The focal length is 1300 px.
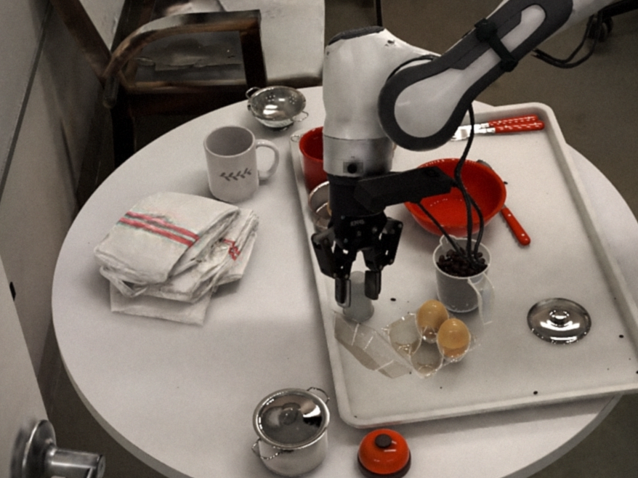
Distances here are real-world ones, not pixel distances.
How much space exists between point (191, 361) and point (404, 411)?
317 mm

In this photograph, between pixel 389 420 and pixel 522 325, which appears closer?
pixel 389 420

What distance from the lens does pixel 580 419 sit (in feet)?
5.737

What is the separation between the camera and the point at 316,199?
2.061m

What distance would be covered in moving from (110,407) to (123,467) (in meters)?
0.865

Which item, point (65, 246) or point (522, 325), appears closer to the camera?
point (522, 325)

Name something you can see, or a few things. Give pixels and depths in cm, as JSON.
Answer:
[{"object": "orange dome", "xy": [387, 453], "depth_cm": 167.3}, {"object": "red-handled utensil", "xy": [530, 127], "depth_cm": 219.1}, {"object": "towel", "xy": [155, 227], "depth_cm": 194.6}, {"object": "white mug", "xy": [223, 144], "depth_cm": 211.6}]

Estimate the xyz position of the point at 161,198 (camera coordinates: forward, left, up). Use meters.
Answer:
(2.021, 0.244, 0.063)

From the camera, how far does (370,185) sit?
1.565 metres

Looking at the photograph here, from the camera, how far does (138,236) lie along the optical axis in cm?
194.5

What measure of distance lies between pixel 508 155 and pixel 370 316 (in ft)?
1.421

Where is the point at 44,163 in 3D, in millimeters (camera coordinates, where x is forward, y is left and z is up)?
(2814, 593, 163)

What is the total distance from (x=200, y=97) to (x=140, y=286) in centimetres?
102.3

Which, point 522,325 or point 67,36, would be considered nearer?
point 522,325

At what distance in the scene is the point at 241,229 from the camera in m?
1.978

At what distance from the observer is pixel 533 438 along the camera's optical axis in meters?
1.729

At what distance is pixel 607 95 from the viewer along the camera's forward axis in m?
3.451

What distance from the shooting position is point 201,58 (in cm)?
292.9
